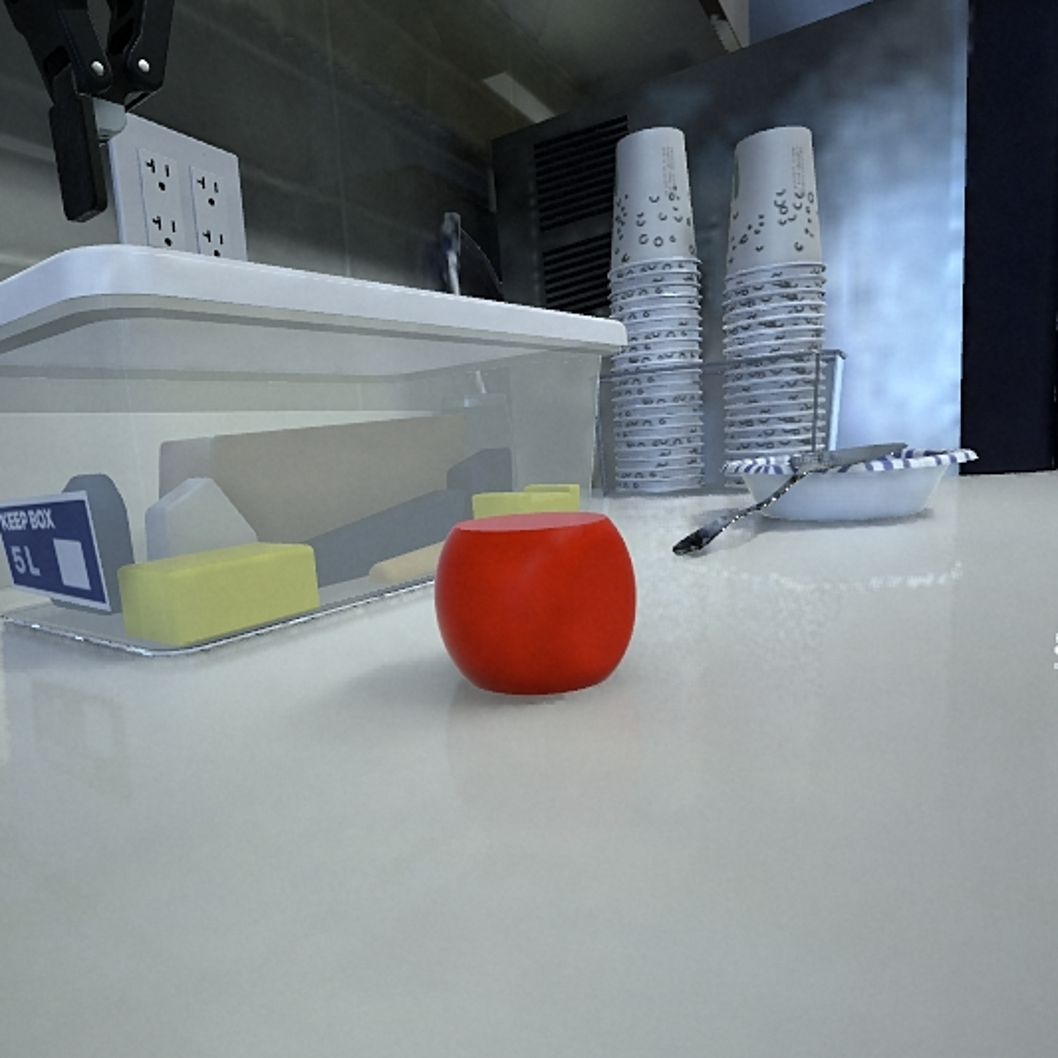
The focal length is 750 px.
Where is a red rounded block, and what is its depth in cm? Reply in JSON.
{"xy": [509, 630], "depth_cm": 18.6}
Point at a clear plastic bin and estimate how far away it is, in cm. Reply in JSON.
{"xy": [92, 530], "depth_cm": 25.6}
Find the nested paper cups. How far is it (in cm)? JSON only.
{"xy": [779, 197], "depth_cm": 64.8}
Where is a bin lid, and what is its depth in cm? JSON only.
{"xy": [376, 296], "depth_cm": 28.4}
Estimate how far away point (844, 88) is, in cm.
69.9
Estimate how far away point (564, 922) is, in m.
0.103
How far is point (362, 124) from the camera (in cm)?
76.3
